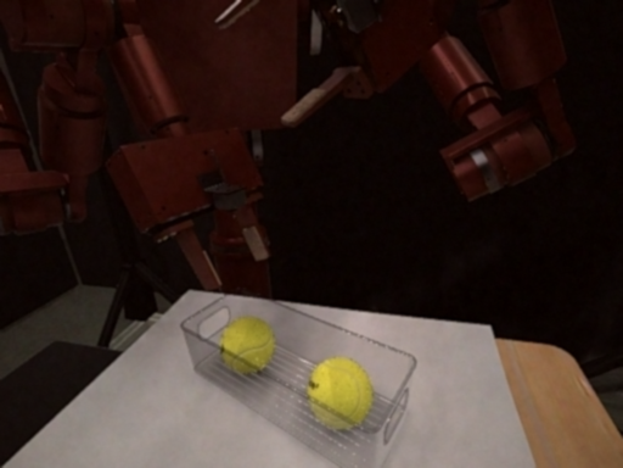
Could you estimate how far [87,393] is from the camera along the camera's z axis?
1.353 feet

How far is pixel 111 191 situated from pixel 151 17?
3.706 ft

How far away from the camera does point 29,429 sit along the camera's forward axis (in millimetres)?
577

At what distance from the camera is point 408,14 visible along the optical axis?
0.931 feet

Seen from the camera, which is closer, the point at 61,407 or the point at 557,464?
the point at 557,464

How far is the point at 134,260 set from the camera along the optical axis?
1575 millimetres

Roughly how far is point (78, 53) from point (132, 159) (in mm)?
133

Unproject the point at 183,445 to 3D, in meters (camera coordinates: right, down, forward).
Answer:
(-0.128, 0.211, 0.347)

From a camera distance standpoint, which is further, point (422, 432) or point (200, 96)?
point (200, 96)

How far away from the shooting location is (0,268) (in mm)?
1668

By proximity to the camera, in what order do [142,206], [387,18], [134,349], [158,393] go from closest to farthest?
[387,18]
[142,206]
[158,393]
[134,349]

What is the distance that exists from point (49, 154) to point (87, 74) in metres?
0.12

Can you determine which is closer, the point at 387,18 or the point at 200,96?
the point at 387,18

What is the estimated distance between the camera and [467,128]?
536mm

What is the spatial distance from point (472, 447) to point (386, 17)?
0.39m

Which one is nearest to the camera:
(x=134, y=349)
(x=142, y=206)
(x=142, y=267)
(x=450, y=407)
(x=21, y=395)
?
(x=142, y=206)

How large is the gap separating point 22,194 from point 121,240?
1.19 m

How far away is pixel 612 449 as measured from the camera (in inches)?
13.61

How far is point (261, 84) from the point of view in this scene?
59.2 cm

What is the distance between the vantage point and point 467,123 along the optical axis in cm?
52.7

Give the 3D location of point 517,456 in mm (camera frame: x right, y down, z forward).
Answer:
(192, 206, 323)

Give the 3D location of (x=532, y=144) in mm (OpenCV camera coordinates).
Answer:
(276, -112, 434)

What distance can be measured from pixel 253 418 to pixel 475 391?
248 millimetres
